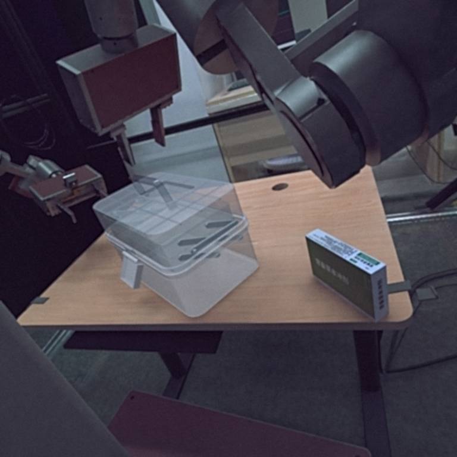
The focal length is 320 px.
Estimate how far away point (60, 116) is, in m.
1.715
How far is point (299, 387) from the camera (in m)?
1.051
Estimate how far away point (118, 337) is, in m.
0.676
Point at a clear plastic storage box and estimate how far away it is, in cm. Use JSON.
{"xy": [185, 223], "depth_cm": 50.5}
